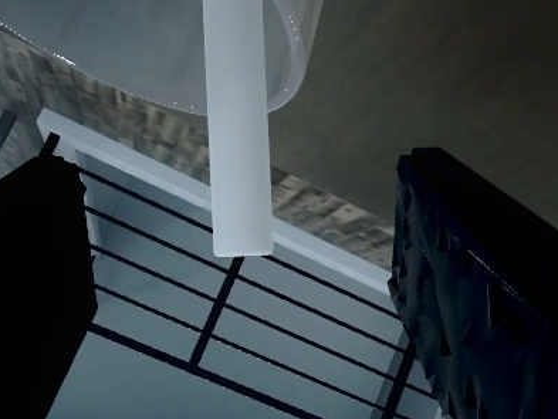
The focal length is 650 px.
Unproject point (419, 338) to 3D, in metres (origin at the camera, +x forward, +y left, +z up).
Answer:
(0.079, -0.017, -0.016)

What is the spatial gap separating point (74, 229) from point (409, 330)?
1.78 inches

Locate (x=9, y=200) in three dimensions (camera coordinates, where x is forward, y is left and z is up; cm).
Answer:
(7.0, 2.9, 0.1)

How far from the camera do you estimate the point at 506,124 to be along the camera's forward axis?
302mm

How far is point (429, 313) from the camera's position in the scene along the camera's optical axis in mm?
73

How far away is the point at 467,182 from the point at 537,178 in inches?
11.30

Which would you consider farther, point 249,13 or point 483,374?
point 249,13

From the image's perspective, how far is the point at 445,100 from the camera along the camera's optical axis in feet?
0.999

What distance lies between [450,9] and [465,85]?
0.163ft

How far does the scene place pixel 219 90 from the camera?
12.1 cm

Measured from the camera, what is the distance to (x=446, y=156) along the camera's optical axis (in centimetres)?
8.5

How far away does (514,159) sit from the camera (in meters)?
0.329

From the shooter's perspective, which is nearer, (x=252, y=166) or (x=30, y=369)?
(x=30, y=369)

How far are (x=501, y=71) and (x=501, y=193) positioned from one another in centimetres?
21.6

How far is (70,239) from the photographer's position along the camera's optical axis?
0.081 m

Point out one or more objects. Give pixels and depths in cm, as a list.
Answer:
- white straw (237, 112): 12.0 cm

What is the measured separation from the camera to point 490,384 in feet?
0.175

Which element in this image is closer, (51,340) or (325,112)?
(51,340)
